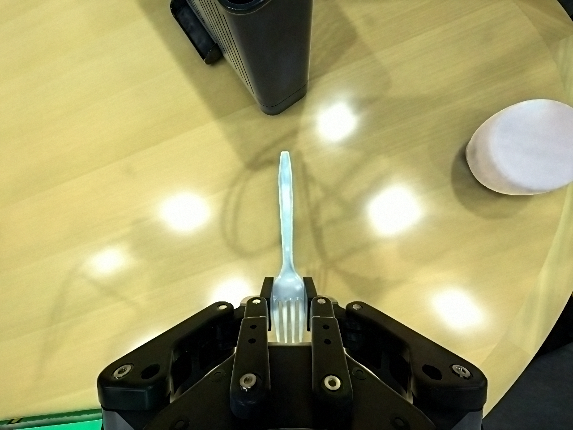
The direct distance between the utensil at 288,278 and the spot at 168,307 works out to 15.4 cm.
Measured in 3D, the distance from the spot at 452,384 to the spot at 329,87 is 24.1 cm.
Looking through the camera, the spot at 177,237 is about 22.7 cm away.
